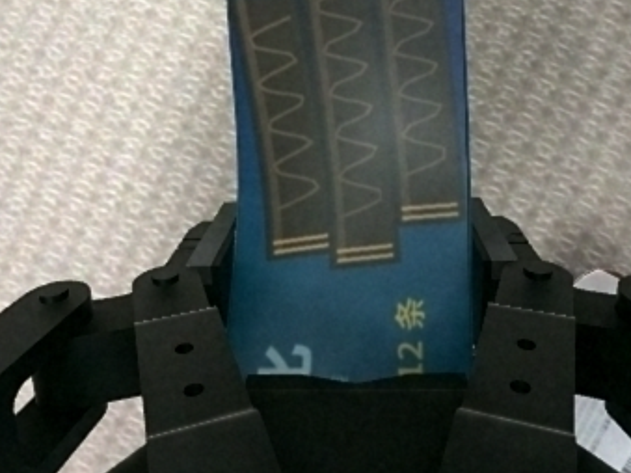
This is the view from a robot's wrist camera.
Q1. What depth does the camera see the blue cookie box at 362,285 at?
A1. It's 12.4 centimetres away.

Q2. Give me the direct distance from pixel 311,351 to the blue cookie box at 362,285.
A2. 1.6 centimetres or so.

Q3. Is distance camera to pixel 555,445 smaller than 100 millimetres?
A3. yes

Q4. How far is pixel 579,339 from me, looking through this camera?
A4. The camera is 10.7 centimetres from pixel 579,339.

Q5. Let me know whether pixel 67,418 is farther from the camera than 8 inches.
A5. no

